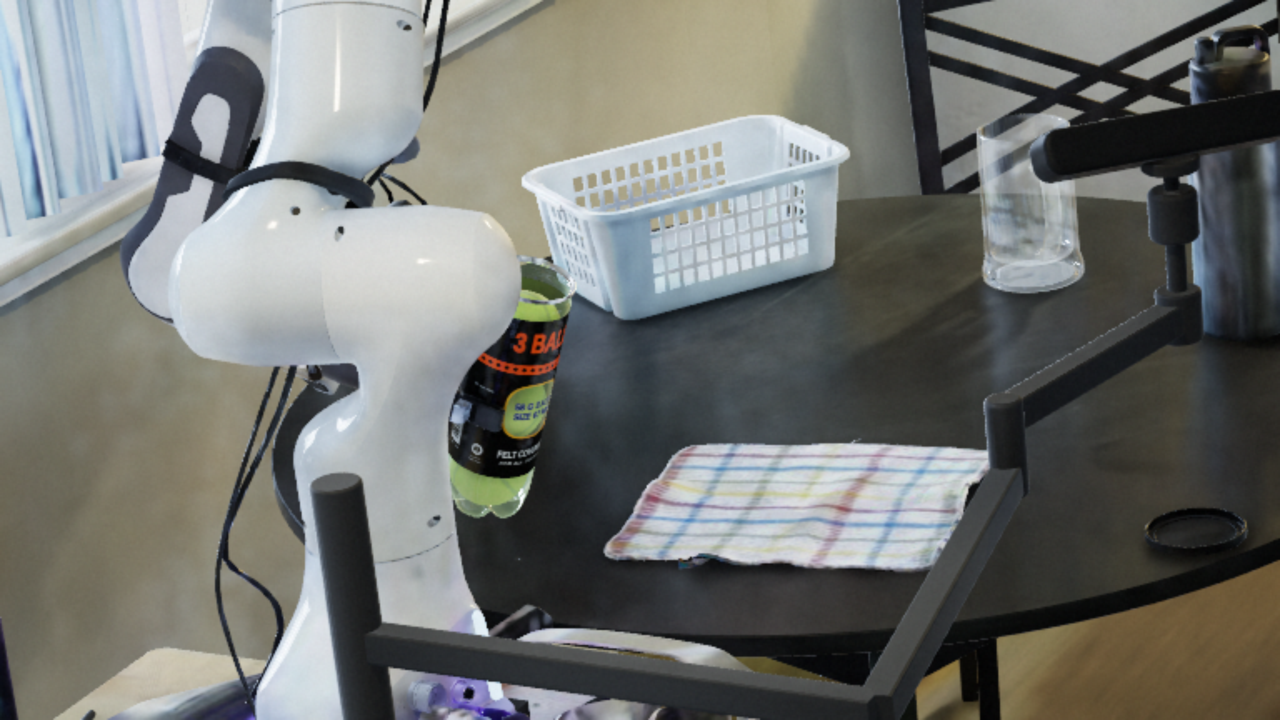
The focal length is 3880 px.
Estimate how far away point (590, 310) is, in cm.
375.1
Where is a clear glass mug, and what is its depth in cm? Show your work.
Position in the image: (1045, 252)
Edge pixels: (1018, 115), (1035, 291)
Apparent size = √((1035 − 1018)² + (291 − 115)²) = 177 px
Real size ≈ 17.3 cm
Depth = focal length × real size ÷ apparent size = 3880 × 17.3 ÷ 177 = 379.2 cm
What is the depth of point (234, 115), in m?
3.038
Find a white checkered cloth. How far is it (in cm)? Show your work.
Position in the image: (724, 502)
Edge pixels: (636, 500), (963, 507)
Apparent size = √((963 − 636)² + (507 − 500)²) = 327 px
Real size ≈ 27.7 cm
Depth = focal length × real size ÷ apparent size = 3880 × 27.7 ÷ 327 = 328.7 cm
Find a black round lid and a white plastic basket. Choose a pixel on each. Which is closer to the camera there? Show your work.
Black round lid: at (1209, 532), depth ≈ 309.9 cm
White plastic basket: at (610, 274), depth ≈ 369.4 cm
Compare the depths: 309.9 < 369.4
Closer: black round lid
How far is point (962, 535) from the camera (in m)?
2.273
